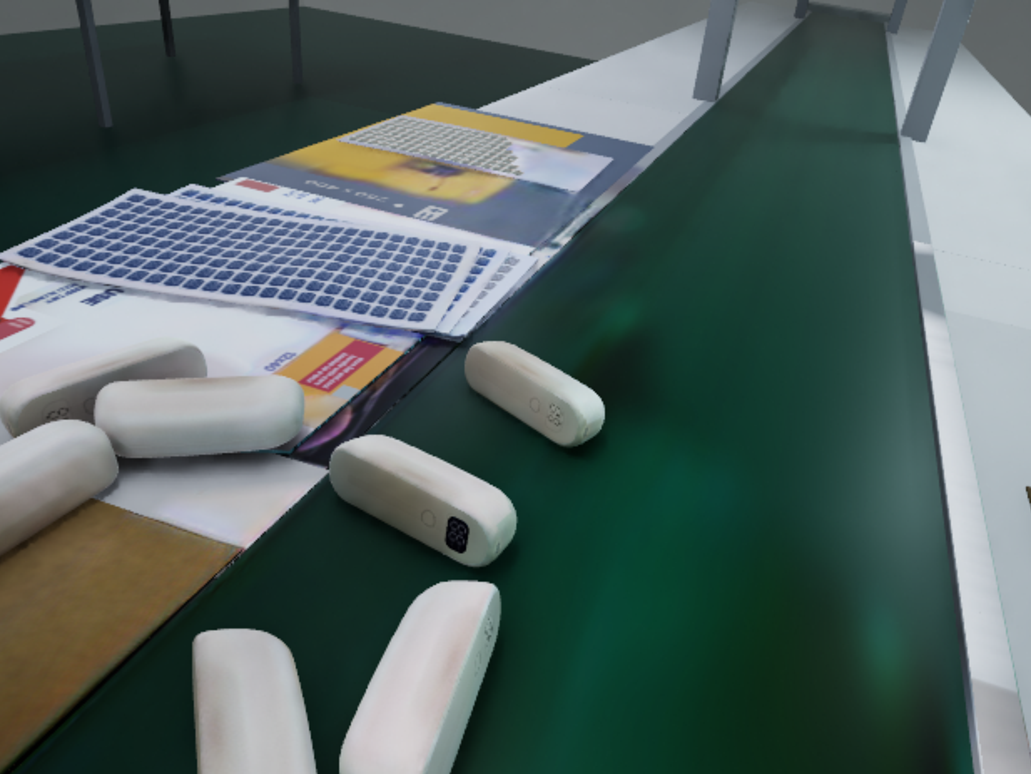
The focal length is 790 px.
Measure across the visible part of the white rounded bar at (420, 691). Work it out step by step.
True size ≈ 4.4 cm
Edges: (372, 675), (472, 710)
Apparent size = √((472 - 372)² + (710 - 675)²) = 106 px
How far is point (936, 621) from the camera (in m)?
0.42
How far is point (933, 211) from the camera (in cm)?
109.2
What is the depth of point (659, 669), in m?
0.37
